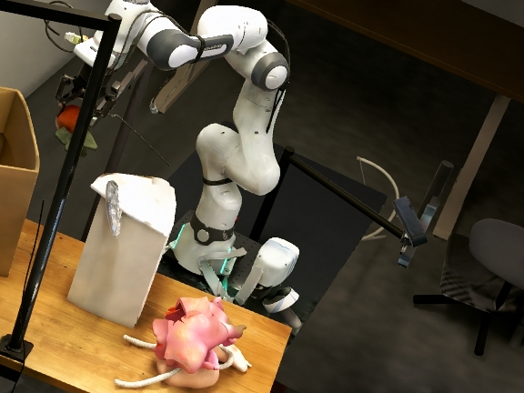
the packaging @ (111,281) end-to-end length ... 0.36 meters
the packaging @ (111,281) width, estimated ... 0.19 meters
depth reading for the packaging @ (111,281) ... 3.99 meters
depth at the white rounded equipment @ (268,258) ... 4.35 meters
